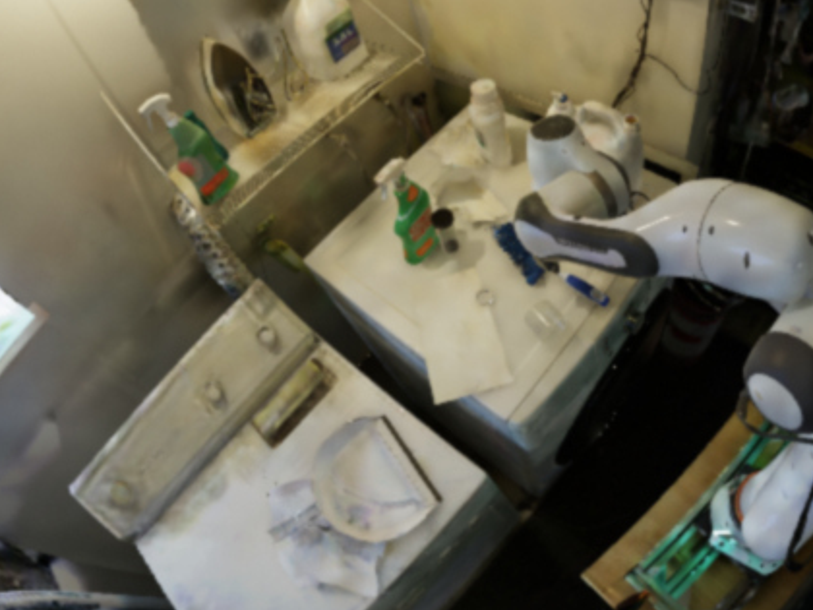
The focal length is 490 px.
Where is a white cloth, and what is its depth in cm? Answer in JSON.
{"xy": [446, 312], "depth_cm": 101.4}
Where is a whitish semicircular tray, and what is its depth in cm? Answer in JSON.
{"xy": [397, 483], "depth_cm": 89.5}
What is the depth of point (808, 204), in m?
1.276
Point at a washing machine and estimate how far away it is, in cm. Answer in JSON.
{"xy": [583, 428], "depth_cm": 104.9}
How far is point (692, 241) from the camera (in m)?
0.444
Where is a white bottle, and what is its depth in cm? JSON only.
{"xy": [494, 157], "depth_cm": 119.8}
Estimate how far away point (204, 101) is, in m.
1.103
